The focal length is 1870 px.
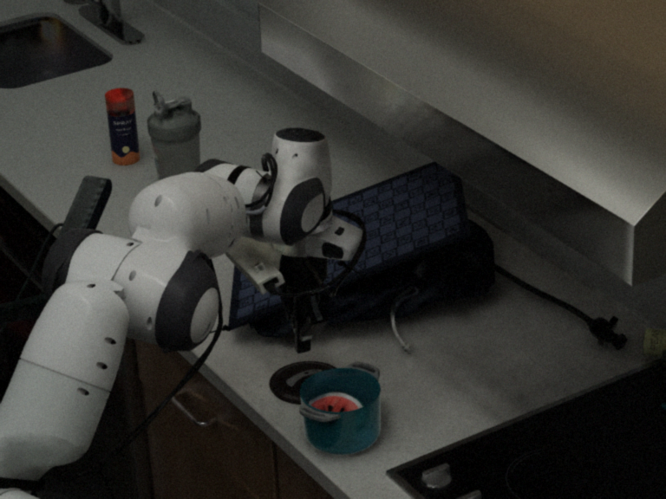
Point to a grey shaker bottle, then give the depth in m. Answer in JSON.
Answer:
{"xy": [174, 116], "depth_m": 3.154}

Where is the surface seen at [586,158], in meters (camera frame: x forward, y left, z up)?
(1.960, -0.266, 0.096)

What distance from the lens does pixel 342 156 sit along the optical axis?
11.330 ft

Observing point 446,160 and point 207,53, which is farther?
point 207,53

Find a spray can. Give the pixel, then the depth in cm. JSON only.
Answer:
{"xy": [123, 142], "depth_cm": 343.6}

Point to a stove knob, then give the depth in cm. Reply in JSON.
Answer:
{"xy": [428, 477], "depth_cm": 254.6}

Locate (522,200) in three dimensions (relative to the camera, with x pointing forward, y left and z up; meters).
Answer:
(2.034, -0.206, 0.053)

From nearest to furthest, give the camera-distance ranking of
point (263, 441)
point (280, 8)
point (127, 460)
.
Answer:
point (280, 8) < point (263, 441) < point (127, 460)

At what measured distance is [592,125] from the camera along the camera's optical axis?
1983 millimetres

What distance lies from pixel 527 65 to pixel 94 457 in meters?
1.62

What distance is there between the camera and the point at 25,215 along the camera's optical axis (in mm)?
3442

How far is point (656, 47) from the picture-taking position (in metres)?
2.00

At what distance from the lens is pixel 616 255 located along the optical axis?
6.278ft

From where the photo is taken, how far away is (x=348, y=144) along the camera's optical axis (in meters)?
3.50

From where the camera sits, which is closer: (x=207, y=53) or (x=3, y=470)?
(x=3, y=470)

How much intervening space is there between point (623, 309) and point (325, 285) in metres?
0.60

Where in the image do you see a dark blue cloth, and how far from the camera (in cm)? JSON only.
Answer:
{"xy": [454, 261], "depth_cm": 293.0}

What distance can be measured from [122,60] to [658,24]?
2.04m

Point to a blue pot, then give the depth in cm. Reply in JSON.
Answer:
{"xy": [358, 426], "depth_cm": 260.1}

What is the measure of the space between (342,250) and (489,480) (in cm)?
37.9

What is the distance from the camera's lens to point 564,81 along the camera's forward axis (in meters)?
2.04

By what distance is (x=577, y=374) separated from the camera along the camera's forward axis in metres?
2.78
